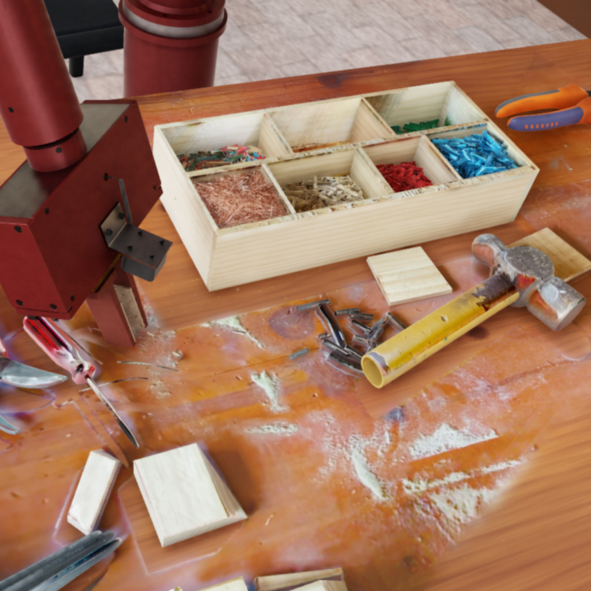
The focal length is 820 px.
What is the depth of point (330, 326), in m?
0.656
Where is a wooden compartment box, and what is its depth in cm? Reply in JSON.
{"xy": [484, 207], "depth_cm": 73.8}
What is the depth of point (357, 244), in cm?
70.3
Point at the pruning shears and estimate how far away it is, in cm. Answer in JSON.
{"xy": [0, 366], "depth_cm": 57.7}
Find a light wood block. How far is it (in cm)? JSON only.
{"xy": [184, 500], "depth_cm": 52.9}
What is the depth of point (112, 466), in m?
0.543
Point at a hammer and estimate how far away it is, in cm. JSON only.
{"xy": [532, 287], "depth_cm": 67.8}
